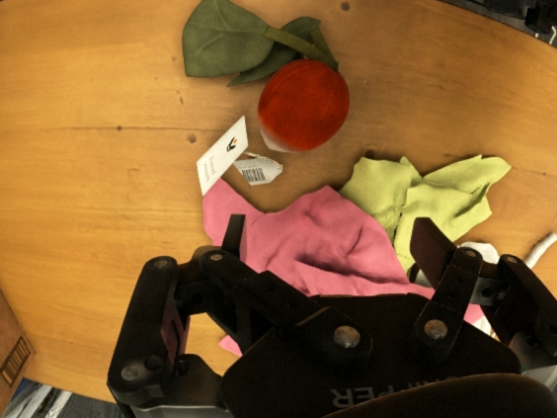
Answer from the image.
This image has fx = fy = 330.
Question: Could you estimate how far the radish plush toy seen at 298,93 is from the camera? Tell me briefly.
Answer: 0.208 m, roughly.

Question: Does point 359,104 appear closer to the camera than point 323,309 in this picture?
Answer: no

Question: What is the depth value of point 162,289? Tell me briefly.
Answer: Maybe 0.097 m.

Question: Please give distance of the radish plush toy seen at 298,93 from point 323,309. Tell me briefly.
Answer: approx 0.161 m

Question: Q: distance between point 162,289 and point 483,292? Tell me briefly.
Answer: approx 0.122 m

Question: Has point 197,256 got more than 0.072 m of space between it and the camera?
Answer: yes

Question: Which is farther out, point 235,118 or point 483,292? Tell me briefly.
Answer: Point 235,118, I'd say.

